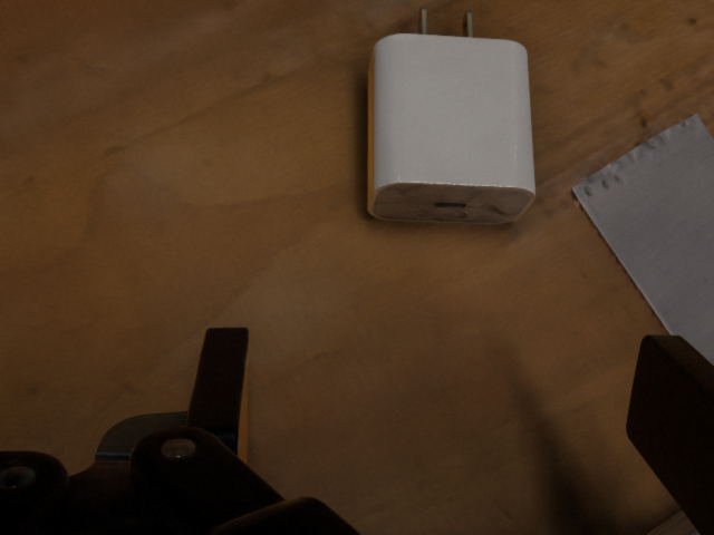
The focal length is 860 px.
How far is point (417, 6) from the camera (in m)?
0.254
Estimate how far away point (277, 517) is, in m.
0.088
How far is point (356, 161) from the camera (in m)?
0.238
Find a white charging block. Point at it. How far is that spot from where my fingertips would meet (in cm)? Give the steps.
Where the fingertips would meet: at (434, 358), depth: about 16.6 cm
White charging block: at (432, 114), depth: about 21.3 cm
Ahead = object depth - fingertip depth = 21.3 - 16.6 = 4.7 cm
Right of the fingertips: about 0.4 cm
Down from the fingertips: about -5.6 cm
Distance = sqrt(ahead^2 + right^2 + down^2) = sqrt(4.7^2 + 0.4^2 + (-5.6)^2) = 7.3 cm
